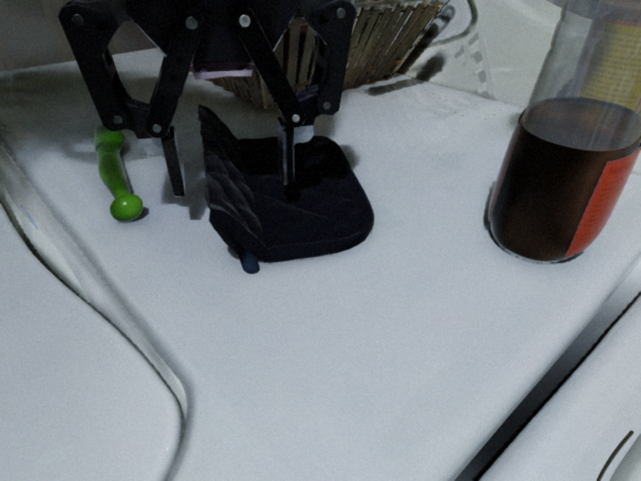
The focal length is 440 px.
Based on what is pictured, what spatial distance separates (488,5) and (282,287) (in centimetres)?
43.7

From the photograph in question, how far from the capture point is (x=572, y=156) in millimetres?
216

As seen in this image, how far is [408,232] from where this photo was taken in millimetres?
281

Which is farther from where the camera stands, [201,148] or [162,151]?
[201,148]

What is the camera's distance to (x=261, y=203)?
297mm

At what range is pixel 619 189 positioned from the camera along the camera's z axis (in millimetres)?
233

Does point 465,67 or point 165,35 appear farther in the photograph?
point 465,67

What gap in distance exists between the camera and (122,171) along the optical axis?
1.064ft

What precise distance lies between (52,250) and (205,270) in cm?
14.1

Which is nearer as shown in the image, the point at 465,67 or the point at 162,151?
the point at 162,151

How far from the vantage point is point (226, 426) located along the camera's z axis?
0.18 metres

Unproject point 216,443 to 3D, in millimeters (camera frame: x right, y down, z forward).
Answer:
(-41, 80, 175)

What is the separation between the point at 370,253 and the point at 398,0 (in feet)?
1.00

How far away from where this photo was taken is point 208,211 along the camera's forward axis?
0.992 feet

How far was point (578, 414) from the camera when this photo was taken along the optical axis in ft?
0.56

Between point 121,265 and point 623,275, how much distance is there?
11.50 inches

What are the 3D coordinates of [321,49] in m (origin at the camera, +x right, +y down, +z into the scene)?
(0.001, -0.109, 0.253)
